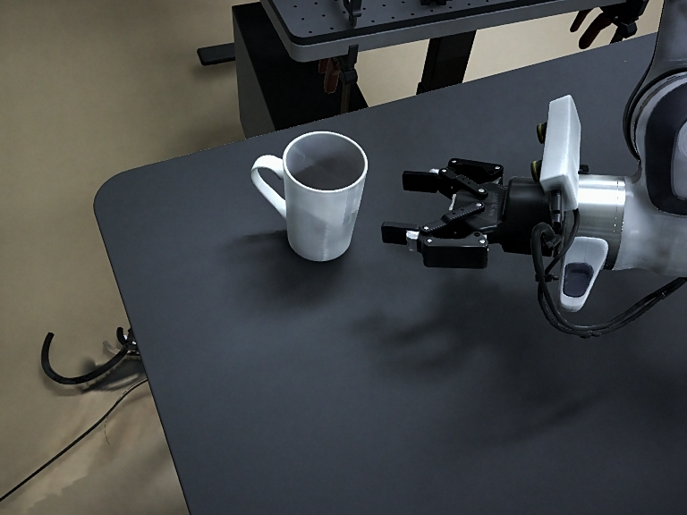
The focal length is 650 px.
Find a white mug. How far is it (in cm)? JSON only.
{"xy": [322, 204], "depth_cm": 63.4}
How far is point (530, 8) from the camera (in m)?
0.977
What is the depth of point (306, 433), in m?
0.608
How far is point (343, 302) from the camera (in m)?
0.695
